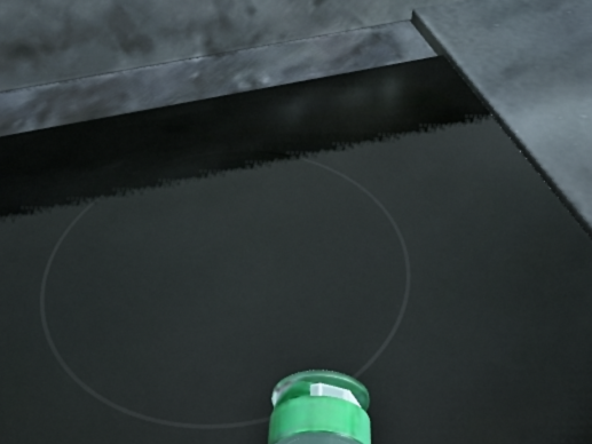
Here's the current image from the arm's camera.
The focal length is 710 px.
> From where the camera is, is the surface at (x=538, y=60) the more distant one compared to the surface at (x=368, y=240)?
Yep
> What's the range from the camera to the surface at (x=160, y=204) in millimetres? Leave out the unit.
326
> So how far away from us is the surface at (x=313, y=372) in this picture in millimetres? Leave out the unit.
209
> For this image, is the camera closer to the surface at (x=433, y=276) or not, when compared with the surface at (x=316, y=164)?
Yep
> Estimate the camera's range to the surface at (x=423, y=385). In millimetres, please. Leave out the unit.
253
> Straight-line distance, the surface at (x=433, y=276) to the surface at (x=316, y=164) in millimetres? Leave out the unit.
86
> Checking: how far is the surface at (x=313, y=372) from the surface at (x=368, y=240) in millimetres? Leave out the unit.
106
